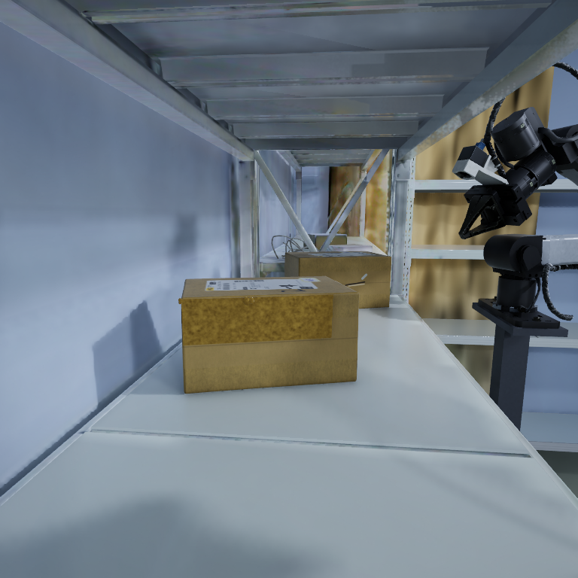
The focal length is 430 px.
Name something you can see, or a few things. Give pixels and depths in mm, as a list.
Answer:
- brown parcel [319, 316]: 471 mm

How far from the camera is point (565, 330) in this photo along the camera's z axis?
0.69 m

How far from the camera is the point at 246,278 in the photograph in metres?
0.57

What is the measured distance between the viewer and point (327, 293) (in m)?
0.47

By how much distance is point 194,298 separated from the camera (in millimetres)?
444

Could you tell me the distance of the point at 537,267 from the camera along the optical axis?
0.74 m

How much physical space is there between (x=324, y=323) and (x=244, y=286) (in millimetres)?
107

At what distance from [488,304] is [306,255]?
36.5 cm

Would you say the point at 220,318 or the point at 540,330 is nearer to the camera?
the point at 220,318

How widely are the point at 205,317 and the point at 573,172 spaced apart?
719mm

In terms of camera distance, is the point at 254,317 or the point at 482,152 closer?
the point at 254,317

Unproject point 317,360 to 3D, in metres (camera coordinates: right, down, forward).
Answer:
(0.032, 0.080, 0.482)

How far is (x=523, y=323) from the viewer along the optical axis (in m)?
0.70

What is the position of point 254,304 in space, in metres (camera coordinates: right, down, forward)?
(-0.036, 0.016, 0.452)

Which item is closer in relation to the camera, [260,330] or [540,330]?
[260,330]

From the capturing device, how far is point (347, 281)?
862 mm

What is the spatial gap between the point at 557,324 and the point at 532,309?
0.07 meters

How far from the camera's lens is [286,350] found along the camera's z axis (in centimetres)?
47.3
